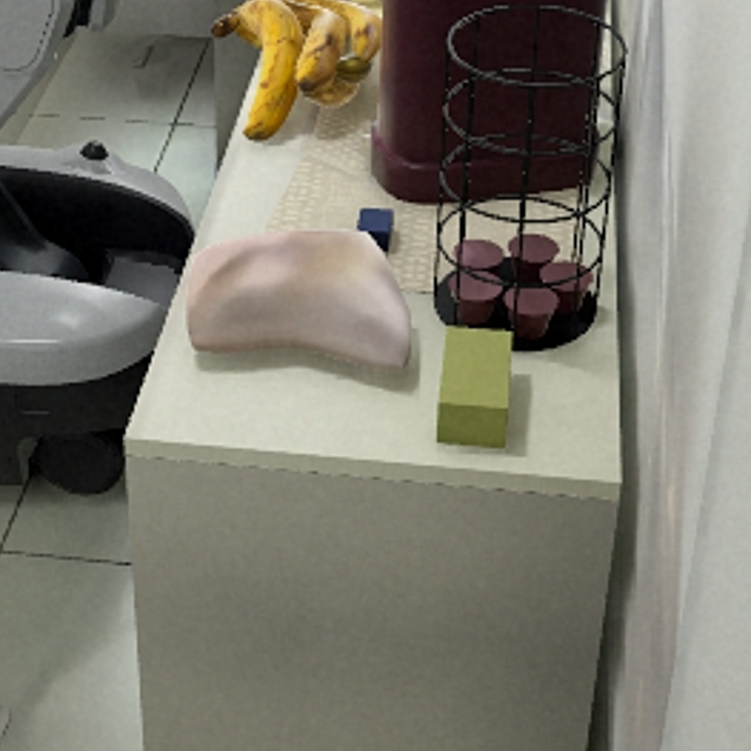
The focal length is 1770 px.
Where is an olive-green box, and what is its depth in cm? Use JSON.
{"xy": [461, 406], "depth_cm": 142.0}
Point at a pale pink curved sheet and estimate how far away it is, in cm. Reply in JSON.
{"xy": [264, 306], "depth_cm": 153.8}
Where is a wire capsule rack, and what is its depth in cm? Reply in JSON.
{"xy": [569, 326], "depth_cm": 157.5}
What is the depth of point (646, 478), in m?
1.37
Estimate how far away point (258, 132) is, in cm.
186.2
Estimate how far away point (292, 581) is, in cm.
151.1
